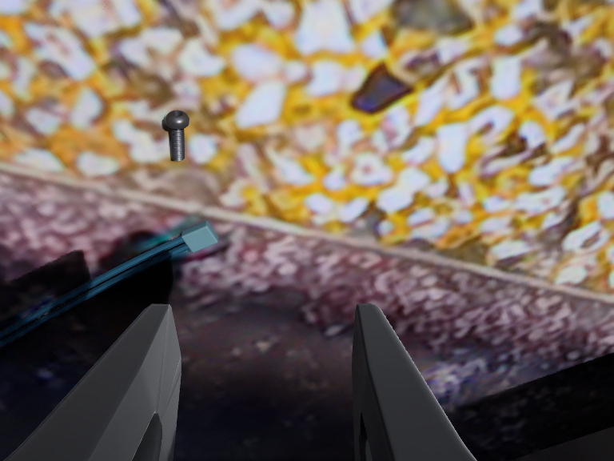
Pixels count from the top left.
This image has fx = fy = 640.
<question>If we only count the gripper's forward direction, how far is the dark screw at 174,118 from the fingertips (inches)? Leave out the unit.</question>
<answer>3.9</answer>
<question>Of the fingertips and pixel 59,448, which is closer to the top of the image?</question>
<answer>the fingertips</answer>
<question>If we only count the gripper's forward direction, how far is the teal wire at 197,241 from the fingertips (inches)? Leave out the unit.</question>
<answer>3.9</answer>
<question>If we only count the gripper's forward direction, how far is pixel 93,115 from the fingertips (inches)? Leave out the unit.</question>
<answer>4.0</answer>
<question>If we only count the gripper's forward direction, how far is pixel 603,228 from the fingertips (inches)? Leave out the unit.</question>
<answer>4.6</answer>
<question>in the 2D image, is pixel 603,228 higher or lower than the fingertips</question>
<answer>higher</answer>
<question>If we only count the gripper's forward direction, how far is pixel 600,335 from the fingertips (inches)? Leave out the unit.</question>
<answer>4.5</answer>
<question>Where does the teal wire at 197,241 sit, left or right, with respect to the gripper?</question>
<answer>left</answer>
